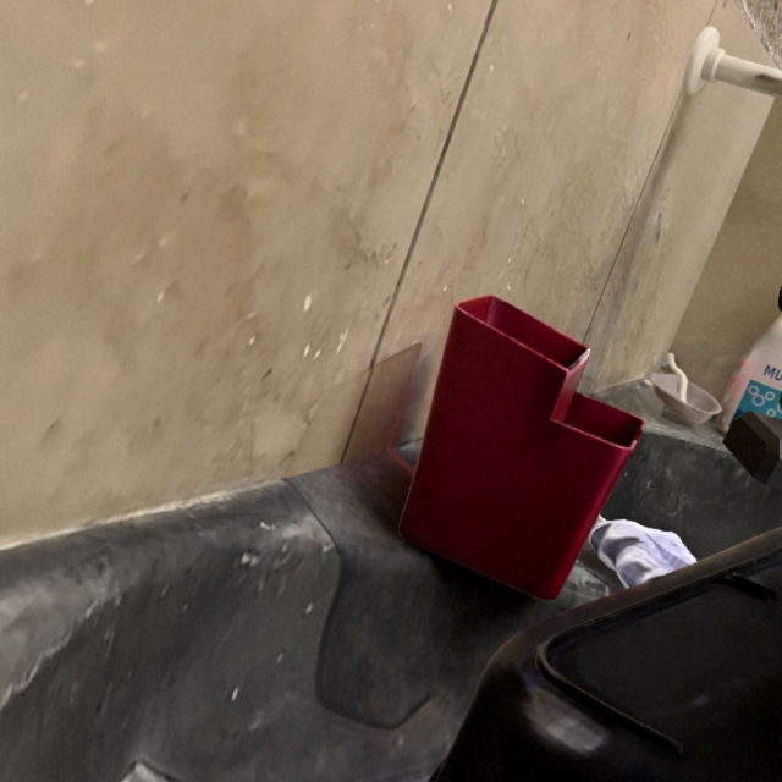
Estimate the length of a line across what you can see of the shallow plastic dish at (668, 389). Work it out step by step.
True span ≈ 7.6 cm
Edges: (648, 375), (710, 416)
Span in pixels = sqrt((710 - 648)^2 + (416 - 375)^2) = 74 px
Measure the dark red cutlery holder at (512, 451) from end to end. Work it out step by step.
True span ≈ 14.1 cm
Edges: (459, 563), (564, 333)
Span in pixels = sqrt((564 - 459)^2 + (563 - 333)^2) = 253 px
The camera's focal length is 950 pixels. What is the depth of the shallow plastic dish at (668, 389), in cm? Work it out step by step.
Distance from the camera = focal length * true span / span in pixels = 950 * 7.6 / 74 = 97.6 cm
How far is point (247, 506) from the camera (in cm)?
43.4
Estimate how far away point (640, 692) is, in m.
0.30
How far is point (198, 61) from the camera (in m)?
0.31
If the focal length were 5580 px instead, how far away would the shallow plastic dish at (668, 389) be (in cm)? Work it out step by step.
Distance from the camera = focal length * true span / span in pixels = 5580 * 7.6 / 74 = 573.1 cm
